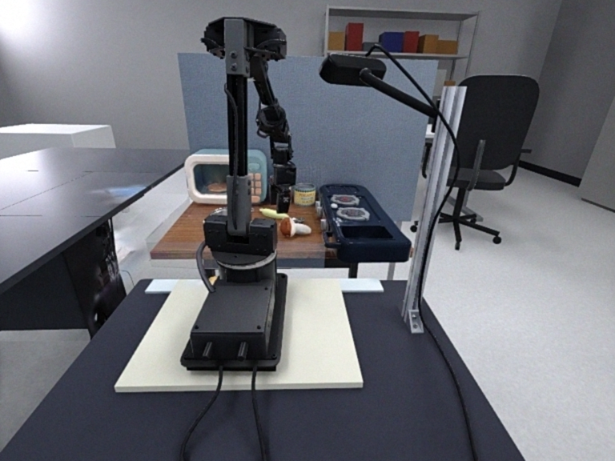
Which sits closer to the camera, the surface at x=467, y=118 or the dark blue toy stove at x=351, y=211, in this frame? the dark blue toy stove at x=351, y=211
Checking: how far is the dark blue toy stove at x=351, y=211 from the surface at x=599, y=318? ~162.6 centimetres
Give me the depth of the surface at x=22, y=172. ~107.5 centimetres
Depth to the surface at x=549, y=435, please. ~102.2 centimetres
